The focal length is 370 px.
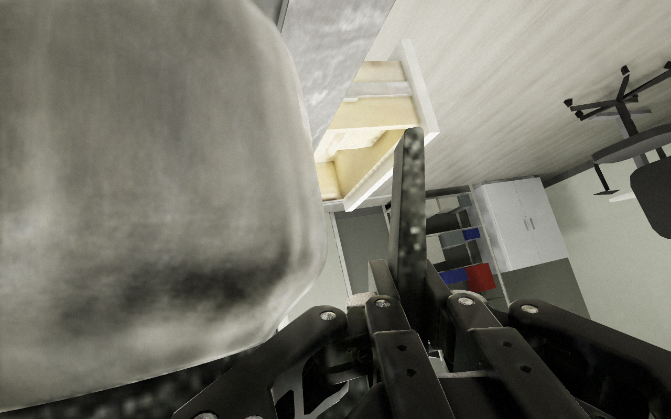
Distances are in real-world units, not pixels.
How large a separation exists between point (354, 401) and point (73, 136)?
0.12 m

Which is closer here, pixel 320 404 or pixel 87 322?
pixel 87 322

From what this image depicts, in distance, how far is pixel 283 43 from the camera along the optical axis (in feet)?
0.49

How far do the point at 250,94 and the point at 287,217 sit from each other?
39 mm

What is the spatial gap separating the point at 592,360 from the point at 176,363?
0.11m

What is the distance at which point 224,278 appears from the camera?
0.317 ft

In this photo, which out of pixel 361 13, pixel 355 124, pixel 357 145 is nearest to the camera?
pixel 361 13

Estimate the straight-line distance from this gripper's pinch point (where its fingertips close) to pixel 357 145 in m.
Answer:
0.52

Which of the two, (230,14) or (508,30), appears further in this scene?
(508,30)

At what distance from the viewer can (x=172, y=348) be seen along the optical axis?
101 millimetres

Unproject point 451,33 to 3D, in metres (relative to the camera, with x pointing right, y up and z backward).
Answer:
(0.515, 0.781, -1.657)

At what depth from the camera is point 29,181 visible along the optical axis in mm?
78

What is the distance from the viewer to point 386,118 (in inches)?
21.53

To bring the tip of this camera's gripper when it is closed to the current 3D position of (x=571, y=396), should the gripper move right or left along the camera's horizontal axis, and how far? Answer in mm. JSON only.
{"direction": "right", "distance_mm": 20}

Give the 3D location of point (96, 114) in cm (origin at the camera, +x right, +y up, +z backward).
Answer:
(-5.5, 2.2, -8.6)

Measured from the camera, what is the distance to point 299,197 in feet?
0.40

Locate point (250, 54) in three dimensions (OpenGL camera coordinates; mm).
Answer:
(-27, 50, -120)

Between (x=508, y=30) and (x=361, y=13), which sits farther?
(x=508, y=30)

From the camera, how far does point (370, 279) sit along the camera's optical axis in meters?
0.16

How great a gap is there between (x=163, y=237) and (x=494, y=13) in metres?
1.86

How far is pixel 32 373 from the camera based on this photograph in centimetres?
8.8

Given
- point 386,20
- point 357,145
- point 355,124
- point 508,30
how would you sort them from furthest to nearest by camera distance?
1. point 508,30
2. point 386,20
3. point 357,145
4. point 355,124

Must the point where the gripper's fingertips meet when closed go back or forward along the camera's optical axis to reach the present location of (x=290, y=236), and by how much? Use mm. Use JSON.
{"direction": "back", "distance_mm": 54}

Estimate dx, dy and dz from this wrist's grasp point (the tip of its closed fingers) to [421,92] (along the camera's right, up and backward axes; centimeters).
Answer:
(10.0, 20.7, -39.2)

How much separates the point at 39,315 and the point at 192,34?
79 mm

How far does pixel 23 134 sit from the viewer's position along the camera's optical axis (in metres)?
0.08

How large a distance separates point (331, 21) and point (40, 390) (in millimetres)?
216
